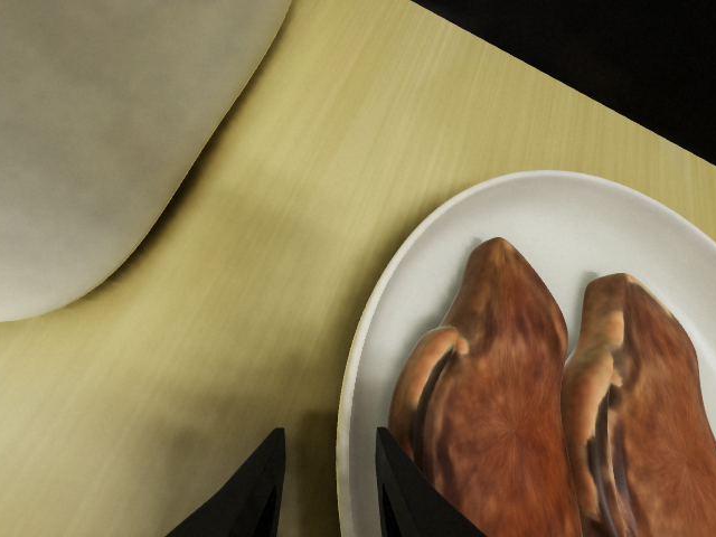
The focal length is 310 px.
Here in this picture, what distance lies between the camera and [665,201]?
0.678 ft

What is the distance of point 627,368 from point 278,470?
136mm

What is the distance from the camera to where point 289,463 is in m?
0.11

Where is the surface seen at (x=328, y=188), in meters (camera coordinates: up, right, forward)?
(0.038, -0.015, 0.144)

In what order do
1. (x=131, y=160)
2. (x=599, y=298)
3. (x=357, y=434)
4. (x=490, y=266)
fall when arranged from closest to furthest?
(x=131, y=160) < (x=357, y=434) < (x=490, y=266) < (x=599, y=298)

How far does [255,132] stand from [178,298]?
8.3cm

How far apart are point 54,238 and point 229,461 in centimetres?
8.5

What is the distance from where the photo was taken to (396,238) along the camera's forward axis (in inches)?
5.74

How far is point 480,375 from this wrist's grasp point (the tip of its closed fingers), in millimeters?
55

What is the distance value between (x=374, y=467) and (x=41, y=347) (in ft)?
0.39

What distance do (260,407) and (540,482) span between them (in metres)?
0.10

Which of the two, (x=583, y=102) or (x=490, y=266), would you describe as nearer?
(x=490, y=266)

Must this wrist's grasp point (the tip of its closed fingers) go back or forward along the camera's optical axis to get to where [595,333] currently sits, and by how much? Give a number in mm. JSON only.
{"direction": "forward", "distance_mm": 42}

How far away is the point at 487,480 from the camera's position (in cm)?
9.9

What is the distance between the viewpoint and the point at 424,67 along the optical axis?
18.6 centimetres

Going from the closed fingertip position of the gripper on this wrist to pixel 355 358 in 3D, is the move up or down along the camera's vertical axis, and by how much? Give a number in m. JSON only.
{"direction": "up", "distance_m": 0.030}

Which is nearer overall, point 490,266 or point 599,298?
point 490,266

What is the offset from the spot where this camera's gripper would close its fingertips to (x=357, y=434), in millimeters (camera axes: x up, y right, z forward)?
(0, 9, 6)

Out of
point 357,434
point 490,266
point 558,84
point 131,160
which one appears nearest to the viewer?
point 131,160

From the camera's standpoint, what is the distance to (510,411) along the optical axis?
4.23 inches

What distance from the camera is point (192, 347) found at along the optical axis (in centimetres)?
10.9

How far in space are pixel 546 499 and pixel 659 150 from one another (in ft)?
0.81

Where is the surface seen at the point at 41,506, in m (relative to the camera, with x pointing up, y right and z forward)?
(-0.070, -0.094, 0.087)

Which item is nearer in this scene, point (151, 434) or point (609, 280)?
point (151, 434)

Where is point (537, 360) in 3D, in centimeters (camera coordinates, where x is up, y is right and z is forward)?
(-3.4, 6.6, 11.7)

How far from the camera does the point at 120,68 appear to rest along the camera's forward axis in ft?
0.22

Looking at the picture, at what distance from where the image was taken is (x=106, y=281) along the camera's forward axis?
0.11 meters
